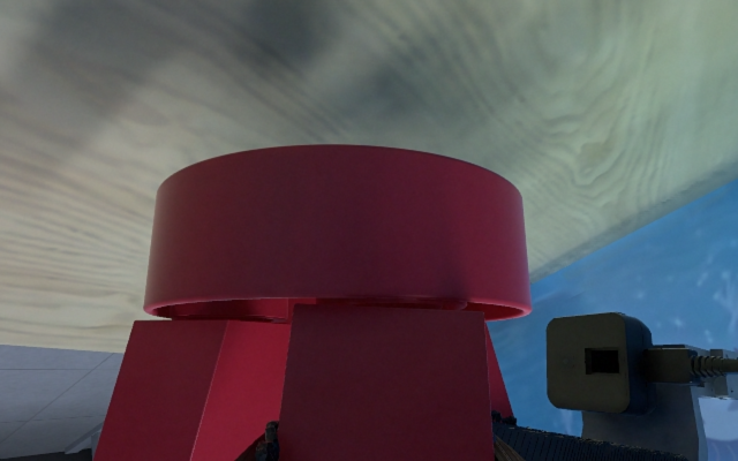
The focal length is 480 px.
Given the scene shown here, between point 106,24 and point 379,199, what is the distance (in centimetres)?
14.5

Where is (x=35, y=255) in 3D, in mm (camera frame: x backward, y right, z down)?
(-262, -183, 14)

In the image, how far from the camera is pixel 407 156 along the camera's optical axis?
0.094 m

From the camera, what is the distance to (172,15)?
0.583 feet

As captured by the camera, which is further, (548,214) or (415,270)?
(548,214)

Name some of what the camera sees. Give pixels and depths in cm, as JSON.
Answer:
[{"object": "red round tabletop", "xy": [397, 223], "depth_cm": 9.0}]

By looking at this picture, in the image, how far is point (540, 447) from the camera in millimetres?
141

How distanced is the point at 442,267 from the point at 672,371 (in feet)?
0.493

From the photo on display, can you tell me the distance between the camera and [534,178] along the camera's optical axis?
15.05 inches

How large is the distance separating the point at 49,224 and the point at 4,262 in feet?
0.133

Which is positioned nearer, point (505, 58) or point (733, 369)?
point (733, 369)

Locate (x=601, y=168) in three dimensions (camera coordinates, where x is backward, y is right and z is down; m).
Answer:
(-0.409, 0.200, -0.053)

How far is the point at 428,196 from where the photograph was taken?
0.093 metres

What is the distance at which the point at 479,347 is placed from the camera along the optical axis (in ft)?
0.274

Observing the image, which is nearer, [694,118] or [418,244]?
[418,244]

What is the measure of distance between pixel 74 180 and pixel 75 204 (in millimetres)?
19

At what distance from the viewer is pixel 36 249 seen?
25.8cm

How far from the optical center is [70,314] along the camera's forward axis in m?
0.322
